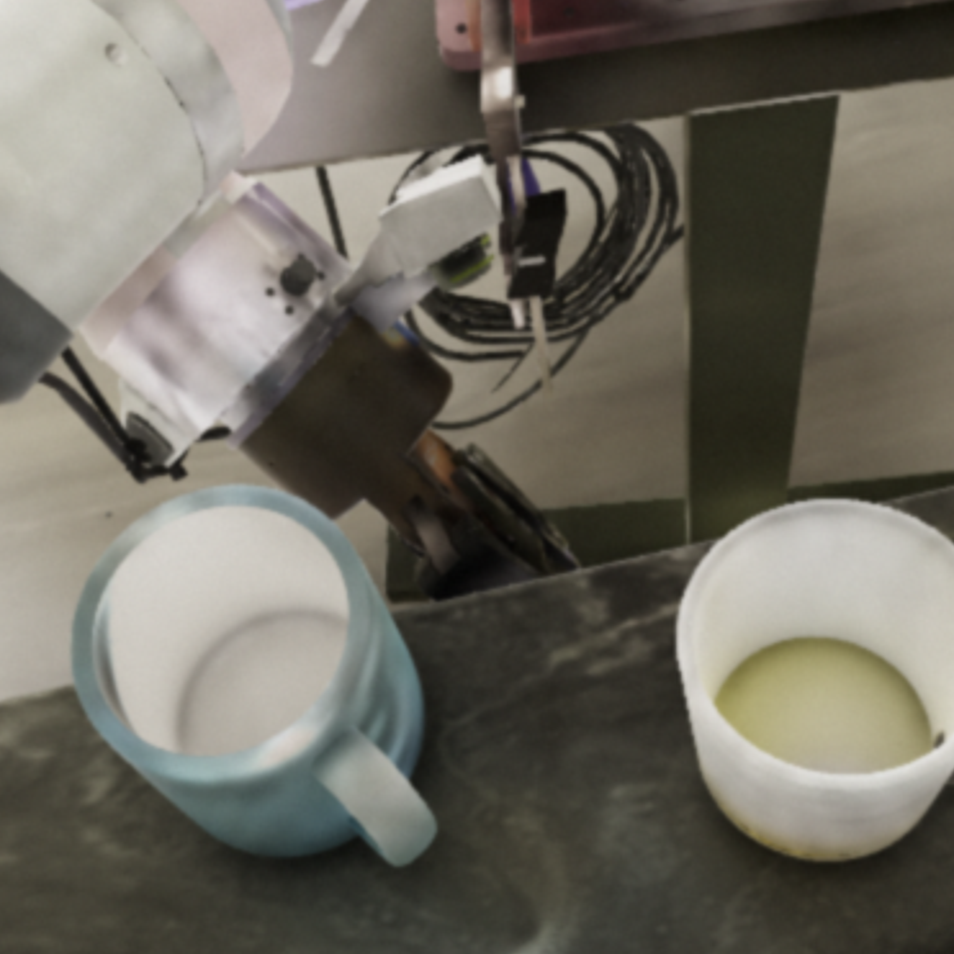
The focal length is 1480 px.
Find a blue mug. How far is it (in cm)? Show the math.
Pixel: (199, 621)
Edges: (159, 506), (330, 848)
Size in pixels = √((330 - 159)² + (848 - 506)²) = 382 px
True size ≈ 11.0 cm
Distance = focal length × true size / size in pixels = 1480 × 11.0 / 382 = 42.6 cm
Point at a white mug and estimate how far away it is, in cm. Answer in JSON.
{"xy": [842, 597], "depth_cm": 39.6}
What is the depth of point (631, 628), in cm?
44.5
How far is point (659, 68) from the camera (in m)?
0.685
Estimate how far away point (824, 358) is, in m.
1.415
